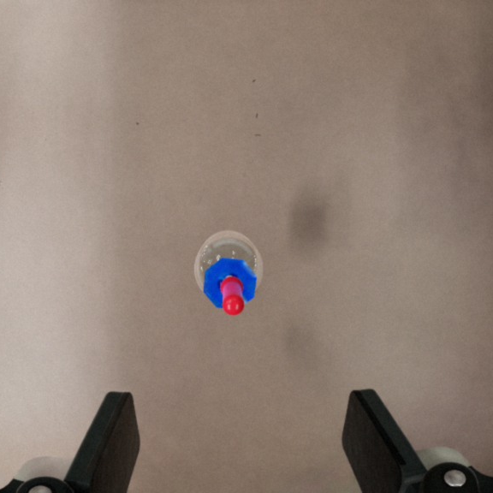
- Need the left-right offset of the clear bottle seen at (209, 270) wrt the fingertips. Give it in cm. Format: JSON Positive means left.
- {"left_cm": 1.6}
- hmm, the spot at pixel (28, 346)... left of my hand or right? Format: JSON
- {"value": "left"}
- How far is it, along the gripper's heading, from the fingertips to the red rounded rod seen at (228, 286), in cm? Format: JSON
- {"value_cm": 12.6}
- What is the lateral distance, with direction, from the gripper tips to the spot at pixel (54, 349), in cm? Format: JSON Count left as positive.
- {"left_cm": 20.4}
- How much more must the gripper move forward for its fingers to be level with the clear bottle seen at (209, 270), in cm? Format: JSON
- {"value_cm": 14.2}
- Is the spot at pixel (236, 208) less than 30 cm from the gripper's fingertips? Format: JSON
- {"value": true}
